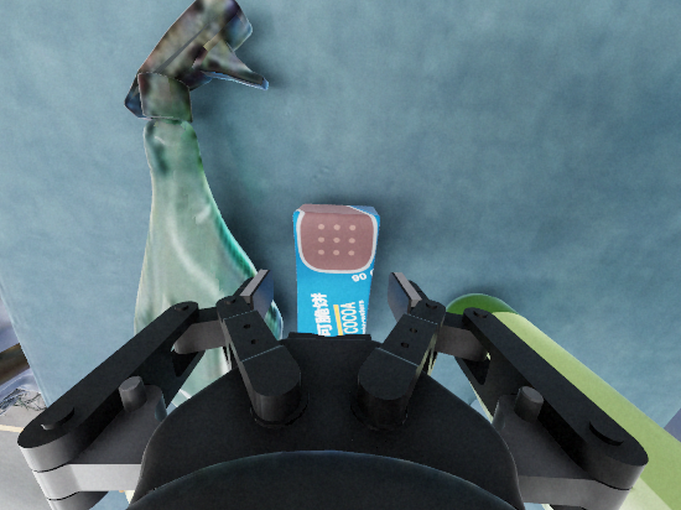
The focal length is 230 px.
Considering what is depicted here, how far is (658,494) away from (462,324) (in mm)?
74

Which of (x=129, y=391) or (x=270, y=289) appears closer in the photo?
(x=129, y=391)

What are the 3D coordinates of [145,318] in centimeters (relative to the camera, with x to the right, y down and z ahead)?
(-12.4, 4.1, 13.8)

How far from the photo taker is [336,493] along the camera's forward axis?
2.3 cm

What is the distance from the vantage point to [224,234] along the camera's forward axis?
0.505 feet

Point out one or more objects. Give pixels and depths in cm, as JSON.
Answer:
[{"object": "blue cookie box", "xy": [331, 260], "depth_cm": 15.6}]

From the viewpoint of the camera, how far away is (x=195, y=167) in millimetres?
135

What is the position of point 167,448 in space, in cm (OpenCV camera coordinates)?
(-3.7, 4.1, 4.8)

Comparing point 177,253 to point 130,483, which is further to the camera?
point 177,253

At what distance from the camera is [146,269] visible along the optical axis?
13.7 centimetres

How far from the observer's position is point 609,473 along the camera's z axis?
0.174 feet

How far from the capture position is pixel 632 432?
3.93 inches

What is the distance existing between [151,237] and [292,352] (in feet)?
0.408

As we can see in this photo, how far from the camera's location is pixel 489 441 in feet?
0.178

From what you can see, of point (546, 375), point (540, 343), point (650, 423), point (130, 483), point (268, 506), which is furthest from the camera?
point (540, 343)

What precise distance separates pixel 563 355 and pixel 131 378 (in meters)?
0.200

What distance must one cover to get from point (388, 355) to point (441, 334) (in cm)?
4.9

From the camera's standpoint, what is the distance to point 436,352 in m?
0.107
